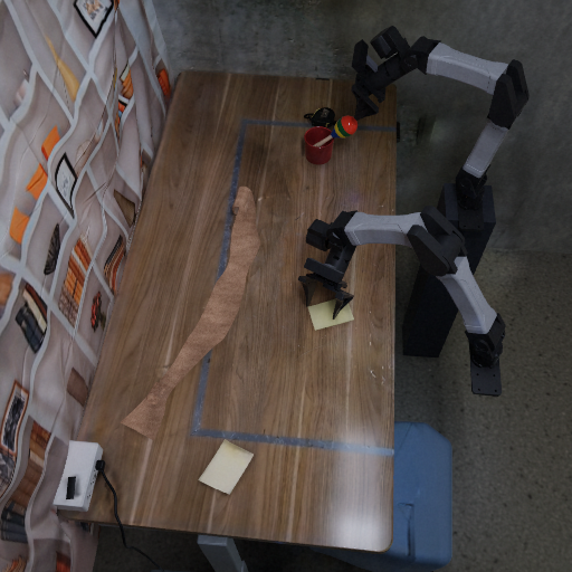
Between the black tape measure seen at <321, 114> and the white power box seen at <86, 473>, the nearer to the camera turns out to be the white power box.
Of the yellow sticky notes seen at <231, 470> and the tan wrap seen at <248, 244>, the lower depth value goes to the yellow sticky notes.
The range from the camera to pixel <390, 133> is 2.00 m.
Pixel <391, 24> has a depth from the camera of 1.96 m.
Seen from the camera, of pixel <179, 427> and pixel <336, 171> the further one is pixel <336, 171>.
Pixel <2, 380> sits 1.09 m from the camera.
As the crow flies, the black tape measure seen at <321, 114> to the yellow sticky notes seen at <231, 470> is 1.14 m.
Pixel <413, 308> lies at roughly 2.33 m from the camera.
